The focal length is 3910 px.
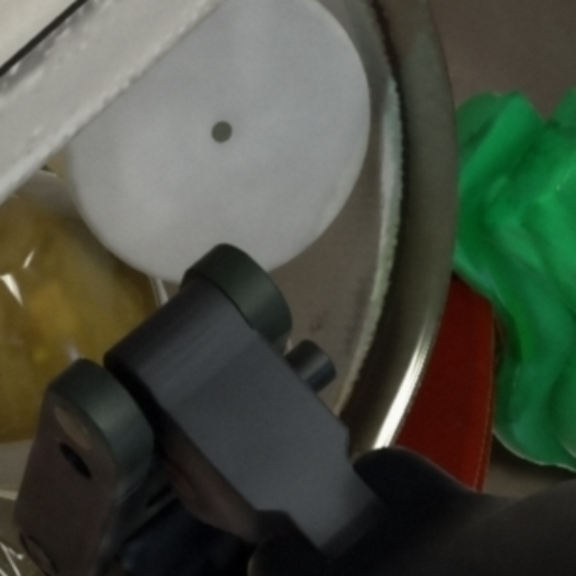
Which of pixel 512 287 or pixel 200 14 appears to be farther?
pixel 512 287

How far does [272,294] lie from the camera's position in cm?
40.1

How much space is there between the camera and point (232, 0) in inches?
20.94

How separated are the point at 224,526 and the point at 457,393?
173mm

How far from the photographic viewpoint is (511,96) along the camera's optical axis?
22.73 inches

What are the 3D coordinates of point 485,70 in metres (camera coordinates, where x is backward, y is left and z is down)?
(-0.649, -0.033, -0.036)

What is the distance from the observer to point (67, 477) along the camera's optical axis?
415 mm

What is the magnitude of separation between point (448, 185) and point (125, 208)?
4.4cm

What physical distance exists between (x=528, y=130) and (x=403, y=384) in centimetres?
7.2

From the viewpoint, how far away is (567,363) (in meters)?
0.590

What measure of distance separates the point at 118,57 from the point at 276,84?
0.189m

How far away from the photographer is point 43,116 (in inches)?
13.59

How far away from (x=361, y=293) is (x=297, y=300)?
0.040 m

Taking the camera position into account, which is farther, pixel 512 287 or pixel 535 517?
pixel 512 287

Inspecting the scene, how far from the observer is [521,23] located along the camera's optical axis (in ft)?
2.065

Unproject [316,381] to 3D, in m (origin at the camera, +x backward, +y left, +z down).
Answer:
(-0.412, -0.003, 0.010)

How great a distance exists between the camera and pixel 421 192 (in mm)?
534

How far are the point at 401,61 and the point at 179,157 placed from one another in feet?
0.114

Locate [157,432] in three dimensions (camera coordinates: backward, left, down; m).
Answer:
(-0.404, 0.013, 0.015)

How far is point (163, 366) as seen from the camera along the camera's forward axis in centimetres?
39.7
